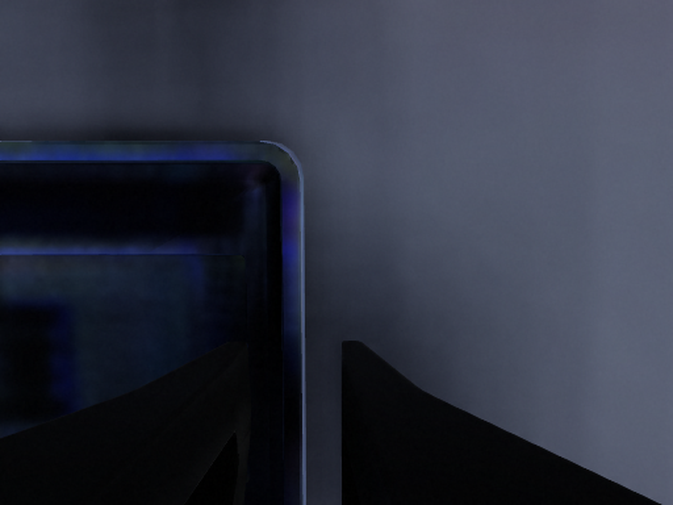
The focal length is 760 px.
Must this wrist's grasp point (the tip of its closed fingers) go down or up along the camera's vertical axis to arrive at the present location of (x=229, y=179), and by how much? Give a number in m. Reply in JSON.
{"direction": "up", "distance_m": 0.030}

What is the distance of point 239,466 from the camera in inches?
3.99

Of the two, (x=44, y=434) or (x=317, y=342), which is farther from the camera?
(x=317, y=342)

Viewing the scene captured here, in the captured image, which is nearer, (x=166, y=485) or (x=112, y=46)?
(x=166, y=485)

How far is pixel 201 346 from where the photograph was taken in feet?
0.409

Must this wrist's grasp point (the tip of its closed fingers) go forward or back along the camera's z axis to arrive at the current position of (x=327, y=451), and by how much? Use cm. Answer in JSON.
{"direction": "forward", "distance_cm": 1.8}

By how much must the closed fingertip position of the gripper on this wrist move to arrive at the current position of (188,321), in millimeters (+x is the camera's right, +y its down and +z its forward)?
(-18, -8, 11)

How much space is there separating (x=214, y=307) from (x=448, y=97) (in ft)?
0.166

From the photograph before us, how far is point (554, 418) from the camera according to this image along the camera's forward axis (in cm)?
13.1

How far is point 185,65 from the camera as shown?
0.121 metres

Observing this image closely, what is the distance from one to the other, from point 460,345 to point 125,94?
0.069 m

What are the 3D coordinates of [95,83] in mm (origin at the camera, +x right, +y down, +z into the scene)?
(-38, -27, 122)

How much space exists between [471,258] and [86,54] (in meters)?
0.070

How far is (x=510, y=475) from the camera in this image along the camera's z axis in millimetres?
51

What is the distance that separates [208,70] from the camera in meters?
0.122

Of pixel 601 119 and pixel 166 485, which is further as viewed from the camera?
pixel 601 119

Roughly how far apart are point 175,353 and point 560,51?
7.9 cm

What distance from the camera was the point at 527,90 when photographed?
122 millimetres

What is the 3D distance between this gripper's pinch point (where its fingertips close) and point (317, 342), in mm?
15

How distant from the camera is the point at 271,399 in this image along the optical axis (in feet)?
0.414

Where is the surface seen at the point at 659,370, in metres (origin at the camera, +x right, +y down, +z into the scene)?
(0.055, 0.020, 0.130)

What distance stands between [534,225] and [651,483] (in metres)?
0.050

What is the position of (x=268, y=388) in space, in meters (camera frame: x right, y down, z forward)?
(-0.011, 0.023, 0.126)

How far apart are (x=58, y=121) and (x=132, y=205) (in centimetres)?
1.8

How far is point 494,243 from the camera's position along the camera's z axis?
0.126 meters
